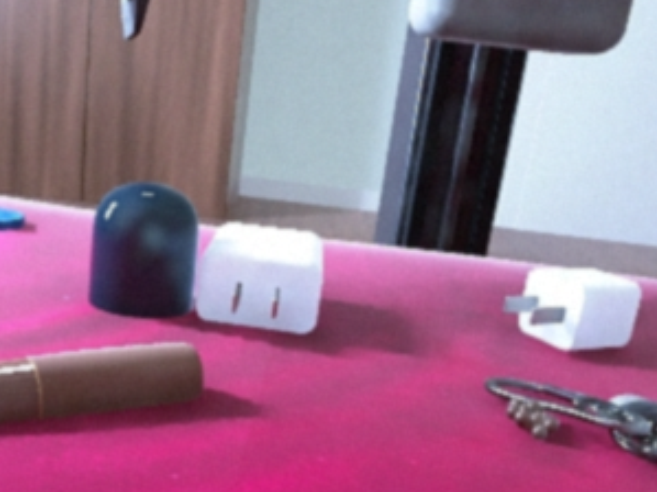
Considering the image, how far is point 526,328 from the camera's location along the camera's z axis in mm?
307

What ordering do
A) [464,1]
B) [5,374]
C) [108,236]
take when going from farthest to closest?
[464,1] > [108,236] > [5,374]

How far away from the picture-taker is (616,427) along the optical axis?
206mm

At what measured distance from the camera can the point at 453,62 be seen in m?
0.816

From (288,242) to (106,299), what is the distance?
67mm

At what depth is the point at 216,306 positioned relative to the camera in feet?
0.866

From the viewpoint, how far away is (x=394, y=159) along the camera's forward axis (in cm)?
88.6

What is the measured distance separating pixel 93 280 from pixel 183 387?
0.085m

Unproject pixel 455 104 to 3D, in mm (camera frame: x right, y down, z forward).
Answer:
(123, -138, 825)

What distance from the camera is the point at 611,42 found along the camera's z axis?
2.313ft

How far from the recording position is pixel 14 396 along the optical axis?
0.164 m

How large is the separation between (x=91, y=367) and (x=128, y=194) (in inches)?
3.57

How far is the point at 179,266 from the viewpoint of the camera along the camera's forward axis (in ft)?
0.851

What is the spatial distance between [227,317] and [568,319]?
0.120 m

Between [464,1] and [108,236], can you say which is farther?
[464,1]

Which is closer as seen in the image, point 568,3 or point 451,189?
point 568,3

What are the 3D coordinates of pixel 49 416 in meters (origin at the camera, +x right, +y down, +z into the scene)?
(-0.062, 0.038, 0.170)
